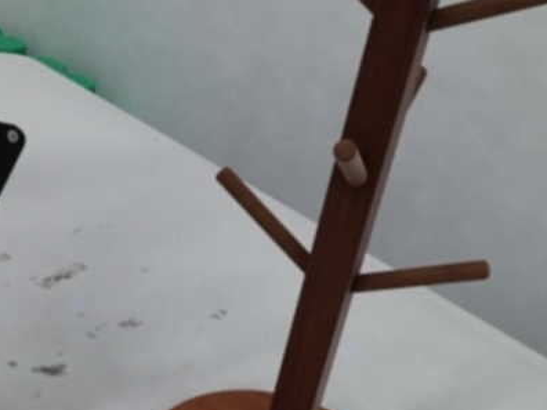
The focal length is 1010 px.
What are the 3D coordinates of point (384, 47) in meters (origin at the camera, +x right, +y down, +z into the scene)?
(0.044, -0.064, 0.425)

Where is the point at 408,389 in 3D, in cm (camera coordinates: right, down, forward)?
(8.7, 12.2, 67.1)

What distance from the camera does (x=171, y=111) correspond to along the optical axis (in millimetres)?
1220

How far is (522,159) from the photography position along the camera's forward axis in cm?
92.0

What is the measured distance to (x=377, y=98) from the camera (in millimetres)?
433

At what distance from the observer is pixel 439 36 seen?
953 mm

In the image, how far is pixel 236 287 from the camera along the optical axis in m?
0.74

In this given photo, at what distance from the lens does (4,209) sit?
0.78 meters

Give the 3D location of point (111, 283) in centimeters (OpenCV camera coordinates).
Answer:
(-11.7, 5.7, 71.4)

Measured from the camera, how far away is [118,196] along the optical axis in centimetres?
84.1

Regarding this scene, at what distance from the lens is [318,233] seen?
46.5cm

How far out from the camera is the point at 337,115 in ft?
3.44
